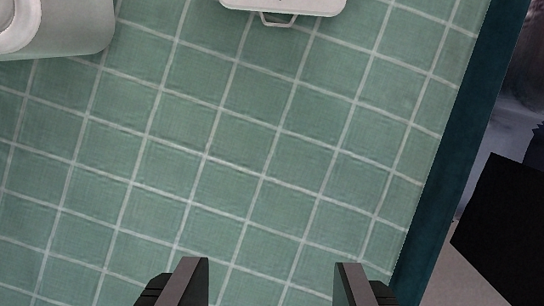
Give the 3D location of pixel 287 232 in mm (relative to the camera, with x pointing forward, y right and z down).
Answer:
(438, 12, 63)

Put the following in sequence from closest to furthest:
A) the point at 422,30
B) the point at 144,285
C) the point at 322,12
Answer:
the point at 322,12 → the point at 422,30 → the point at 144,285

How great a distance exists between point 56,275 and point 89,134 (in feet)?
0.39

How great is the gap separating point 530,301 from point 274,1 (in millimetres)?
390

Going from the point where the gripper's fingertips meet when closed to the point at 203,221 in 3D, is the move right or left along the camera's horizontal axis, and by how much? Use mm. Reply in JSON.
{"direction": "left", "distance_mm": 54}

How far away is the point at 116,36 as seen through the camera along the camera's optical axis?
41.8cm

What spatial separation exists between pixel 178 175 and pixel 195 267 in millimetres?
295

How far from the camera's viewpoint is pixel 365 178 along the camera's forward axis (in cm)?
43.1

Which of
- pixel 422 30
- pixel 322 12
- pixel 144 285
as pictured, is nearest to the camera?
pixel 322 12

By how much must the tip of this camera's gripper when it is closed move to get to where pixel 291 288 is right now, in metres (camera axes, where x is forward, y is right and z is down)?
(0.295, 0.017, 0.069)

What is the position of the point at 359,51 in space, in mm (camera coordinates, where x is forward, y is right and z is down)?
(416, 66, -77)

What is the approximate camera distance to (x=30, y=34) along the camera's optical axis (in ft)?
0.92

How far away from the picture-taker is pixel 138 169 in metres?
0.43

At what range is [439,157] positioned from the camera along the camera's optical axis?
42.9 cm

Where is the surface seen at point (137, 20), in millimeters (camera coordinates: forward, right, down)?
(416, -101, -99)

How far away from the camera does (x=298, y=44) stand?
0.42 metres

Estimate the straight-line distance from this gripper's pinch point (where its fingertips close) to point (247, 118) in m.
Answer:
0.28

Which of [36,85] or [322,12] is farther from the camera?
[36,85]

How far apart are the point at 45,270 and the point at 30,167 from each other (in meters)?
0.08

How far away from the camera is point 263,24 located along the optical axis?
411 millimetres

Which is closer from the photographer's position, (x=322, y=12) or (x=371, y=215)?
(x=322, y=12)

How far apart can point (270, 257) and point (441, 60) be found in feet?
0.66

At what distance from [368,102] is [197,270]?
30.4 cm

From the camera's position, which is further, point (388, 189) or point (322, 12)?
point (388, 189)

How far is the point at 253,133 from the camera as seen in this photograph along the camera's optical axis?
427mm

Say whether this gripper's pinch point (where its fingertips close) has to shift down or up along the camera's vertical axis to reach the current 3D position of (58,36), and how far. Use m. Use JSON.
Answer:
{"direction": "up", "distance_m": 0.106}

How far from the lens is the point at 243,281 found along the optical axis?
44.4 centimetres
